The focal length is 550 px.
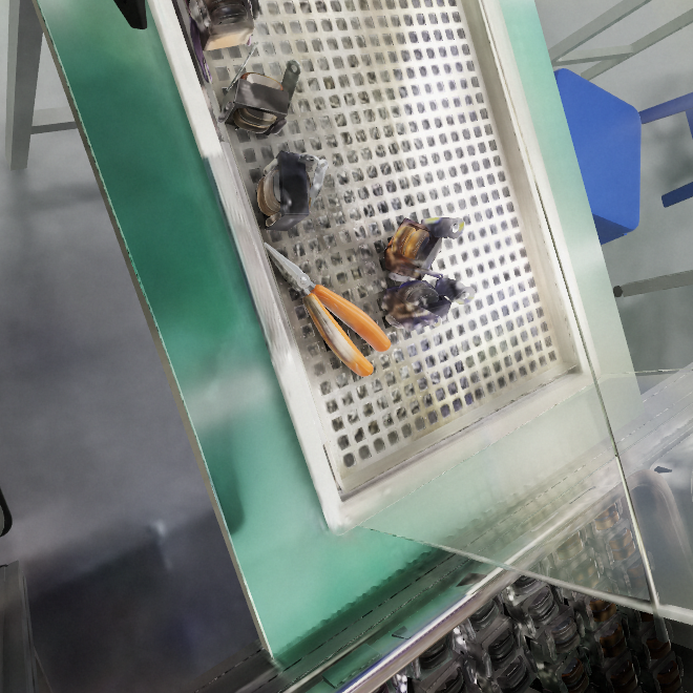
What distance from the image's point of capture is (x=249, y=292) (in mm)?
436

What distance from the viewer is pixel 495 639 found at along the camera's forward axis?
0.470 metres

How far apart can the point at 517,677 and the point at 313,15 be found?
2.000ft

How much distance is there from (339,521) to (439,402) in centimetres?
16.5

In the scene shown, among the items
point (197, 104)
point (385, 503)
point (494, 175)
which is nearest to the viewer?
point (197, 104)

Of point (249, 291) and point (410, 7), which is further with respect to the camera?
point (410, 7)

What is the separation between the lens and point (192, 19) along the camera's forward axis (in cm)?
43.1

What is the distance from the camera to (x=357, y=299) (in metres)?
0.514

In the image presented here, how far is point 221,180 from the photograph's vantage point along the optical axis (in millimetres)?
430

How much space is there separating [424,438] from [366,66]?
361 millimetres

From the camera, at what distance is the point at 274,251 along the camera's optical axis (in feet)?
1.505

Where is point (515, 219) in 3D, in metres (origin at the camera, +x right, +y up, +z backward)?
(0.183, 0.139, -0.653)

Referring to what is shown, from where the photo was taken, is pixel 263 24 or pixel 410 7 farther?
pixel 410 7

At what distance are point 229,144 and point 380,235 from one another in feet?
0.546

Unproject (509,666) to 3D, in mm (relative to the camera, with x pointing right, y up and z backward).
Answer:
(138, -276, -480)

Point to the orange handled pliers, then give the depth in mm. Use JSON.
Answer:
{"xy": [293, 276], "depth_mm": 463}

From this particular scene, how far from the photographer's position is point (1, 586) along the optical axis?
0.784m

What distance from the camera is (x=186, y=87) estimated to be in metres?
0.421
